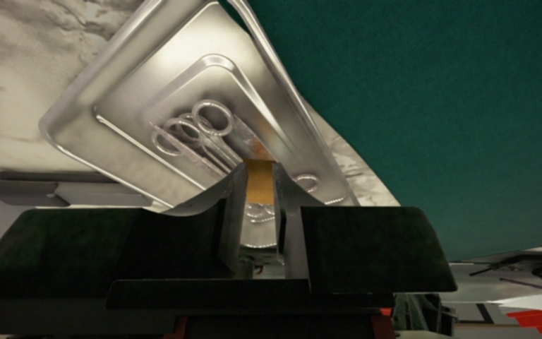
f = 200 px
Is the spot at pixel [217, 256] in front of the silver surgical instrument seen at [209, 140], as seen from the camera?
Yes
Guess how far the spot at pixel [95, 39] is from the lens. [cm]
Roughly 11.3 cm.
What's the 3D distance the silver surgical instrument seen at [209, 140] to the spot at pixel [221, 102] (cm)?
About 3.0 cm.
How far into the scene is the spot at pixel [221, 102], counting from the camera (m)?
I'd estimate 0.138 m.
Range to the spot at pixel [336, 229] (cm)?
It's about 3.2 cm away.
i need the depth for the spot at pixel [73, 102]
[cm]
10.8 cm from the camera.
